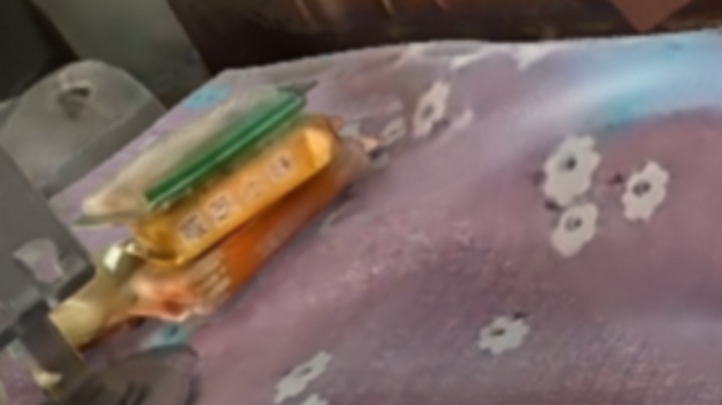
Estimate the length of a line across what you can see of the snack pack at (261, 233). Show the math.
Physical size ~ 11.8 cm
Endpoints: (138, 314), (371, 163)
Apparent size = sqrt((371 - 138)**2 + (314 - 163)**2) = 278 px
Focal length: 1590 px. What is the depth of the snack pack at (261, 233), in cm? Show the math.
Distance = focal length * physical size / apparent size = 1590 * 11.8 / 278 = 67.5 cm
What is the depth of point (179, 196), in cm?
65.9
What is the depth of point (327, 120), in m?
0.681
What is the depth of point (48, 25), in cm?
182.9
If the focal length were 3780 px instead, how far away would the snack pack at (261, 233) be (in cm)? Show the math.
Distance = focal length * physical size / apparent size = 3780 * 11.8 / 278 = 160.4 cm
